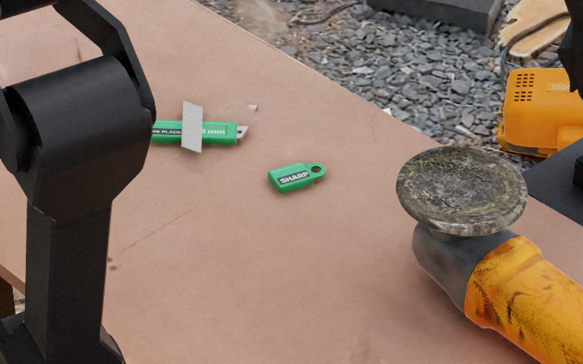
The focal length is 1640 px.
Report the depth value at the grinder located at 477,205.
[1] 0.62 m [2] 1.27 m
[2]

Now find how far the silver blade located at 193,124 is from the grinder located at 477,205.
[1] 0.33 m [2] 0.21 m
[1]

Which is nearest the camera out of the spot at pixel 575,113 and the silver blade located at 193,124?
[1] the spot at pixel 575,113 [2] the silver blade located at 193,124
[2]

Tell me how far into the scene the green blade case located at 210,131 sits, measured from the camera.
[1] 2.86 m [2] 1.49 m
[2]

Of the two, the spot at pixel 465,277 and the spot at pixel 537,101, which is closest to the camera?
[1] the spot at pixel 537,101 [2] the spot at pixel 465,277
[2]

